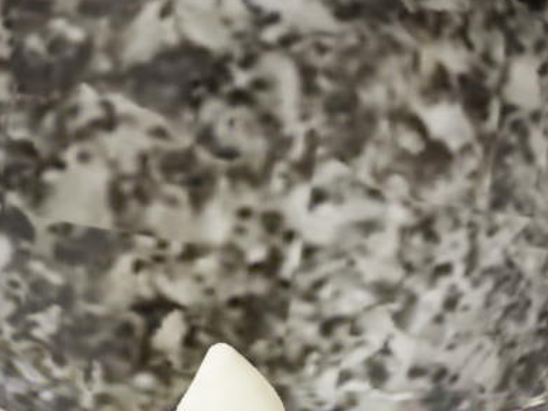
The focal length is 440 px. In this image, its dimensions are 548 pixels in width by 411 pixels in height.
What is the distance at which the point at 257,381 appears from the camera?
0.075 metres

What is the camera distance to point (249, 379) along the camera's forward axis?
2.93 inches

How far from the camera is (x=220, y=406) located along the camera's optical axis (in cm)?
7.1

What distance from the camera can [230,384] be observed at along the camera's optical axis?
0.072 meters

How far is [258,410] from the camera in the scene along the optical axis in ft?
0.236

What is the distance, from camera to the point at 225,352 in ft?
0.245

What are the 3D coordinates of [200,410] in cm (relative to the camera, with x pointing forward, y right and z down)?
(7.1, -1.2, 3.6)

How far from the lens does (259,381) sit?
0.249ft

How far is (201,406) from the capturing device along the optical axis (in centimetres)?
7.2

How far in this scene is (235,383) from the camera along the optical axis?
0.072 metres

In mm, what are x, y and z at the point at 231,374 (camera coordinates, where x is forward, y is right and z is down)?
(73, -7, 30)
